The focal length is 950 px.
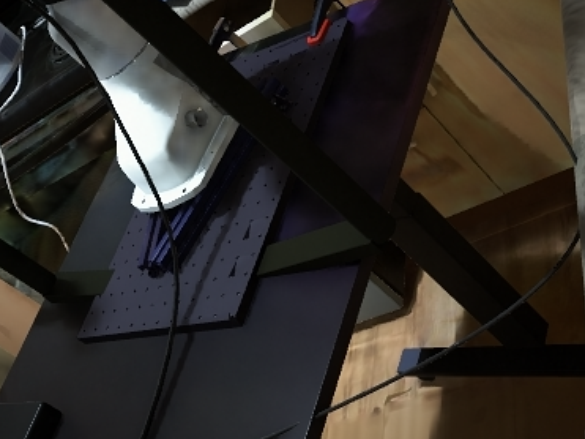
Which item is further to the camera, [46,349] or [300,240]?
[46,349]

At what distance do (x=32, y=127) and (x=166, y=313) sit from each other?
2.764 ft

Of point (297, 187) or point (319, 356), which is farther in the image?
point (297, 187)

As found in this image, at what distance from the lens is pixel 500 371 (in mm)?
1781

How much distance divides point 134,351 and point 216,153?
0.839 ft

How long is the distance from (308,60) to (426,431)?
95.9 centimetres

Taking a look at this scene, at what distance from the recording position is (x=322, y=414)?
2.851 feet

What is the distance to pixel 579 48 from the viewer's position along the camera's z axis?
0.91 meters

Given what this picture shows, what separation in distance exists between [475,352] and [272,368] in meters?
0.98

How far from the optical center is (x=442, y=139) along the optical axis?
1865mm

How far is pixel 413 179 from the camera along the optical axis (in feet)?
6.43

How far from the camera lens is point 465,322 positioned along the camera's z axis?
200.8cm

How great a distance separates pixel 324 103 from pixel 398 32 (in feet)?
0.41

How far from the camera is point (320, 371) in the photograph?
896mm

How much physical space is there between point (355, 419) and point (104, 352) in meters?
1.00

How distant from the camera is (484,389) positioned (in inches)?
73.84

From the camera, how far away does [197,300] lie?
107.8 centimetres

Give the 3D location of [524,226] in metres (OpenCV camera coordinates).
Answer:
(0.500, 0.015, 2.057)

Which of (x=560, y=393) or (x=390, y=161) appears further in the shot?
(x=560, y=393)

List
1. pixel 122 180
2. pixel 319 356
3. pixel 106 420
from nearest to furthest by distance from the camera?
pixel 319 356, pixel 106 420, pixel 122 180

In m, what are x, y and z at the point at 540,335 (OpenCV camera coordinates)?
(0.447, 0.209, 1.723)

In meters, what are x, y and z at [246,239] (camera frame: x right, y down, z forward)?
(-0.052, 0.023, 1.085)

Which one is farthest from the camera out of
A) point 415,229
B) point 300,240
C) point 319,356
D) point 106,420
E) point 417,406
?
point 417,406
